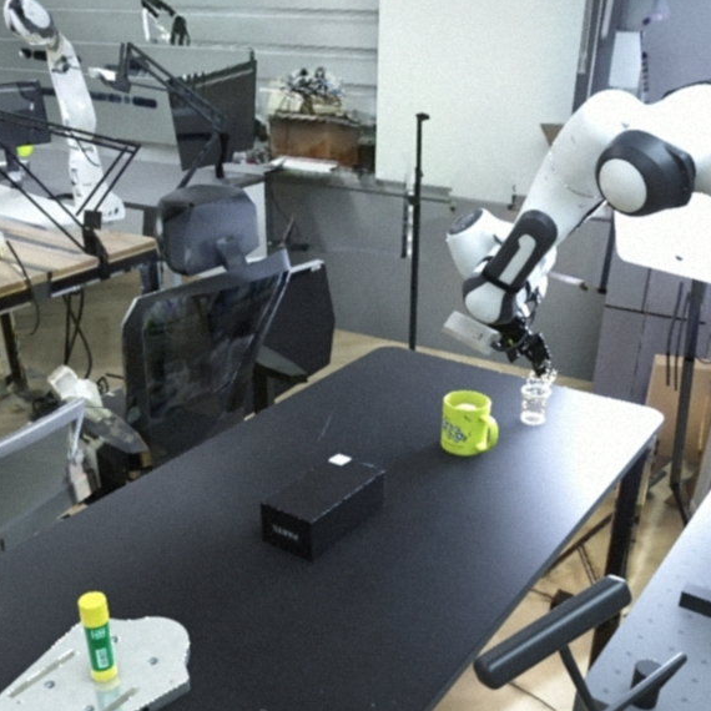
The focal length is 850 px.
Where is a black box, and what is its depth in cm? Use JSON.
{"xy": [332, 488], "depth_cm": 134.5}
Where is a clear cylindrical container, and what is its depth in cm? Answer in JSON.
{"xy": [539, 396], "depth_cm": 167.8}
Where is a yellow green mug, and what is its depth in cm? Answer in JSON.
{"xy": [457, 420], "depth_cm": 156.4}
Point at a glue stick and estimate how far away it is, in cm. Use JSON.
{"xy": [95, 648], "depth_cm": 101.1}
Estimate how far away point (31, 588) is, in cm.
122.9
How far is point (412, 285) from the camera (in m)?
3.03
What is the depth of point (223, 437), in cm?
165.4
